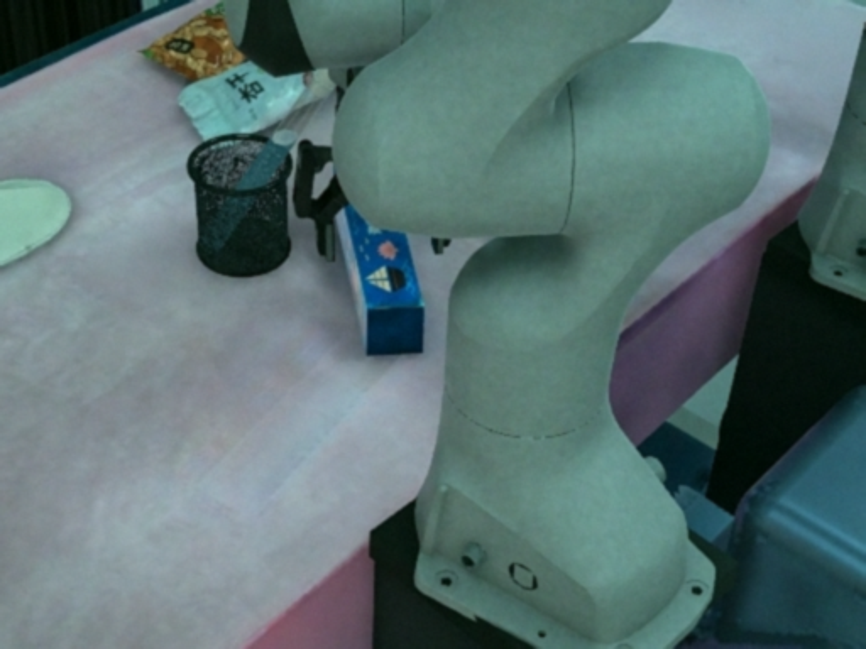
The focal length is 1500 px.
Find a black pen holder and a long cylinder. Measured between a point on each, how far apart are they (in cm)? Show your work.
Black pen holder: at (251, 252), depth ~ 134.6 cm
Long cylinder: at (281, 146), depth ~ 128.4 cm
Difference across the image ~ 9.4 cm
Depth difference = 134.6 - 128.4 = 6.2 cm
Straight-line distance = sqrt(difference across the image**2 + depth difference**2) = sqrt(9.4**2 + 6.2**2) = 11.3 cm
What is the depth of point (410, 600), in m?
1.113
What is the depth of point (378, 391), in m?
1.223
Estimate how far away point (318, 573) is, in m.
1.078
